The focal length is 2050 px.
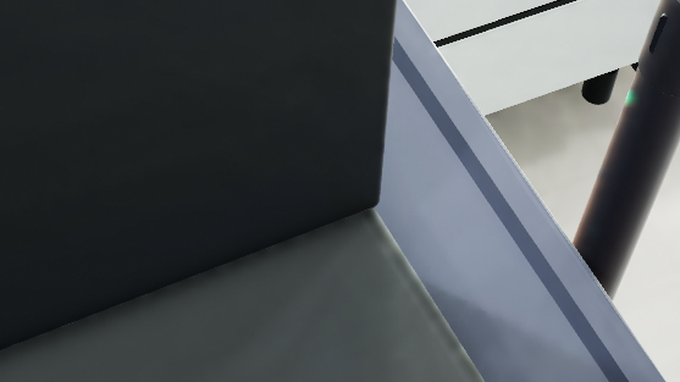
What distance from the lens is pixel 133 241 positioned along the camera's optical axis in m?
0.71

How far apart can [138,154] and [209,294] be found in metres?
0.08

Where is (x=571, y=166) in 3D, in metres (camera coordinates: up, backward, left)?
(0.026, -2.153, -0.243)

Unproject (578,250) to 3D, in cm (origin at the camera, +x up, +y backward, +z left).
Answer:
(-2.4, -81.4, -9.4)

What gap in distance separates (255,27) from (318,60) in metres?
0.04

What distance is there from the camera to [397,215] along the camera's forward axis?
2.656 feet

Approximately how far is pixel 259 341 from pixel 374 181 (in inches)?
2.97

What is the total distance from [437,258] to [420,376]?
8.2cm

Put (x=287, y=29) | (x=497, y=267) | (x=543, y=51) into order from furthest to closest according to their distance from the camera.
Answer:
1. (x=543, y=51)
2. (x=497, y=267)
3. (x=287, y=29)

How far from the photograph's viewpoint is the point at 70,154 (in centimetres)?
66.2

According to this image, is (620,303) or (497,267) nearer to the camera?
(497,267)

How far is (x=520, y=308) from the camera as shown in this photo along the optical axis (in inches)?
31.16

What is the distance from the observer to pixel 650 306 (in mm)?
2066

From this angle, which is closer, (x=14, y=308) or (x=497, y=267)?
(x=14, y=308)

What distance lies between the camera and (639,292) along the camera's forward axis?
207.4cm

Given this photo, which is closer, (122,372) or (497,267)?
(122,372)

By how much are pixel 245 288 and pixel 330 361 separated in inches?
1.65

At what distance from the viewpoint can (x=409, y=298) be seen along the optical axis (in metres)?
0.75

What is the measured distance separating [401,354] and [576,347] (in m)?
0.09

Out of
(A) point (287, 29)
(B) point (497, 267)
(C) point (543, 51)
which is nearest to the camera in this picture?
(A) point (287, 29)

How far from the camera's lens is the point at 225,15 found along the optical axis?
2.145ft

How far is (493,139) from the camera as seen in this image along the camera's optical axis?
0.83m

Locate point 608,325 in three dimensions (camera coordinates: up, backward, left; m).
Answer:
(-0.051, -0.784, -0.102)
